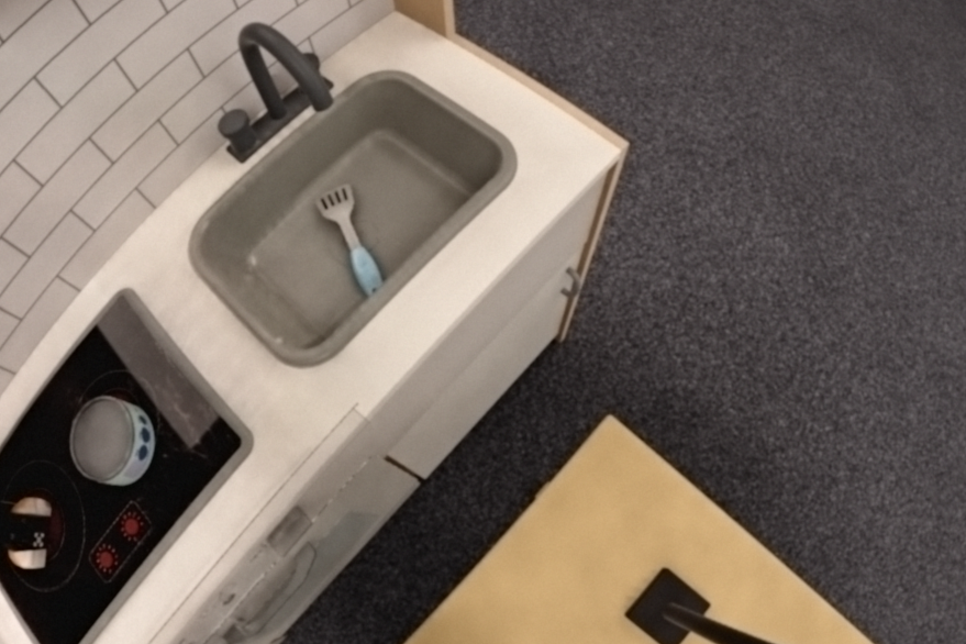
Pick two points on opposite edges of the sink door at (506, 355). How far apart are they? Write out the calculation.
True span ≈ 30.4 cm
Edges: (405, 466), (579, 277)
Apparent span = sqrt((579 - 405)^2 + (466 - 277)^2) = 257 px
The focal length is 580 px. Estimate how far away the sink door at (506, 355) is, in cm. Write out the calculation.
Distance from the camera = focal length * true span / apparent span = 580 * 30.4 / 257 = 68.6 cm
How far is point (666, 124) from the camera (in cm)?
109.4
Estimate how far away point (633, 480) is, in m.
0.395
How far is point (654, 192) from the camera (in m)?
1.049
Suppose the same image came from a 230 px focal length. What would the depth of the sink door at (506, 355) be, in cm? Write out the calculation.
Distance from the camera = focal length * true span / apparent span = 230 * 30.4 / 257 = 27.2 cm
